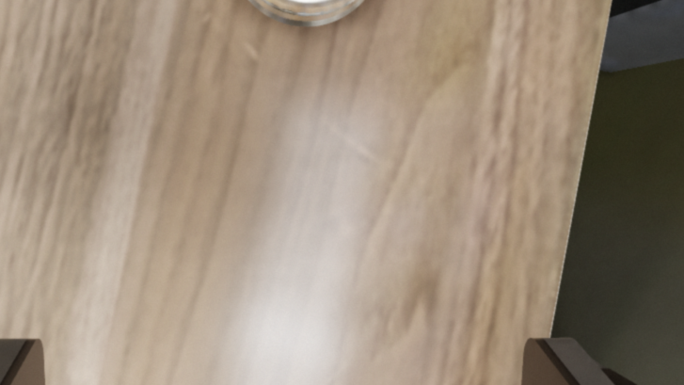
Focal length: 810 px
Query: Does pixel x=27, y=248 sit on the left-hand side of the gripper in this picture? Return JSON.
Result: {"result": true}
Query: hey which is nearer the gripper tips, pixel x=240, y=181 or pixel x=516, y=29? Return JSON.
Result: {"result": "pixel x=240, y=181"}
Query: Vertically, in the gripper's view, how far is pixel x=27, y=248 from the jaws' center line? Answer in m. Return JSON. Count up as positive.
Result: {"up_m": 0.001}
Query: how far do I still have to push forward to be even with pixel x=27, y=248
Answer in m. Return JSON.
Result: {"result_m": 0.062}
